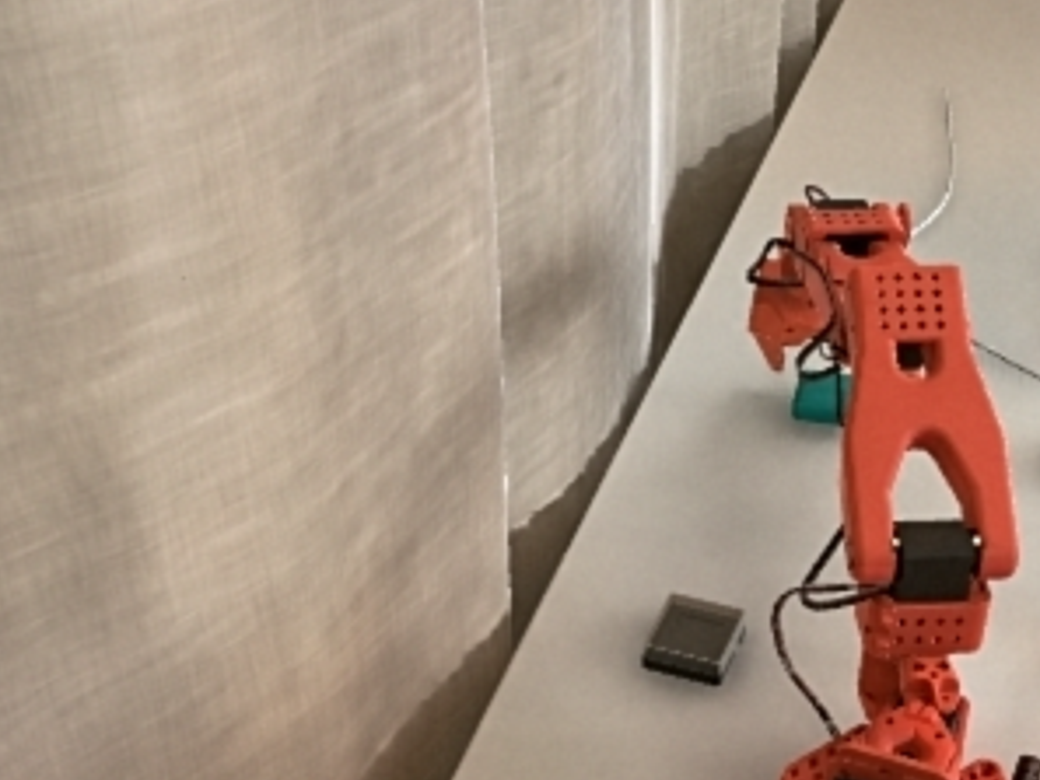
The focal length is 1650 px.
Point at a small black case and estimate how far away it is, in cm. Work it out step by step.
Location: (677, 627)
Endpoints: (652, 628), (738, 650)
Size in the image = √((738 − 652)² + (650 − 628)²) = 89 px
Physical size ≈ 4.5 cm
Distance = focal length × physical size ÷ size in the image = 1650 × 4.5 ÷ 89 = 83.4 cm
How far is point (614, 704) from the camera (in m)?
0.814
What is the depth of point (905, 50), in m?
1.505
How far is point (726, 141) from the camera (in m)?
1.390
